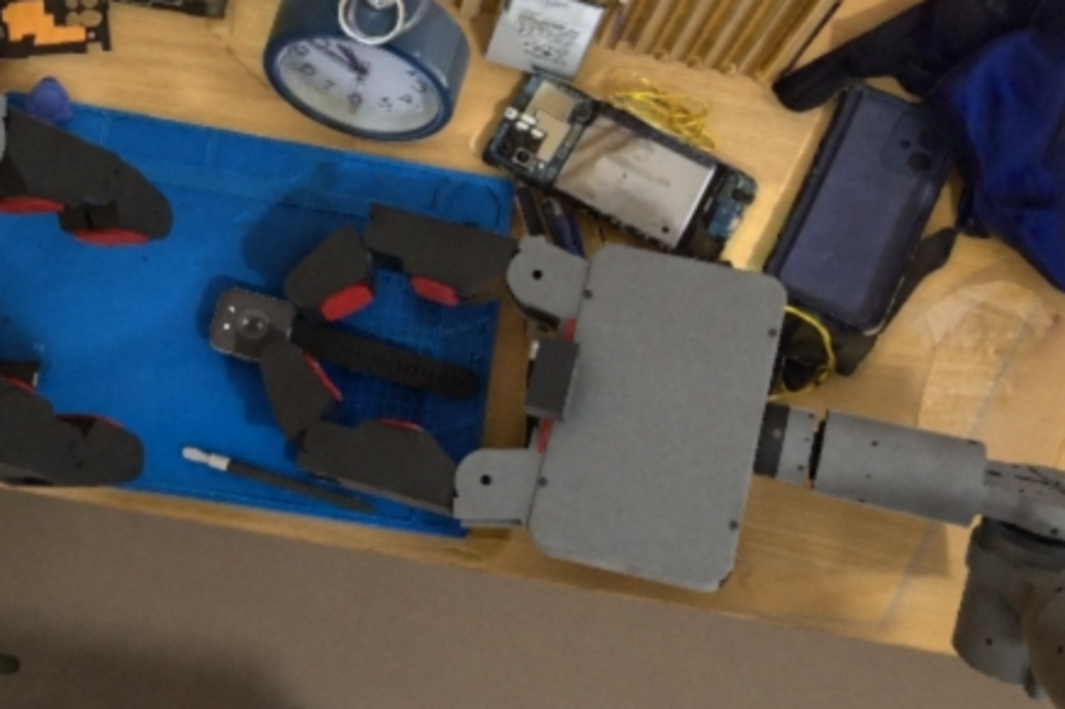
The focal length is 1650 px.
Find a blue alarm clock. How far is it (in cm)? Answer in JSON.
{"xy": [396, 40], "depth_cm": 92.7}
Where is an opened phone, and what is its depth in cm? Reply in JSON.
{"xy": [576, 171], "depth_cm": 104.4}
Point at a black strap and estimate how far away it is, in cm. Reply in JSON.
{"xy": [300, 332], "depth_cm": 97.7}
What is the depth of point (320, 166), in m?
1.024
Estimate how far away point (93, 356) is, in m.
0.973
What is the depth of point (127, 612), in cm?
165.4
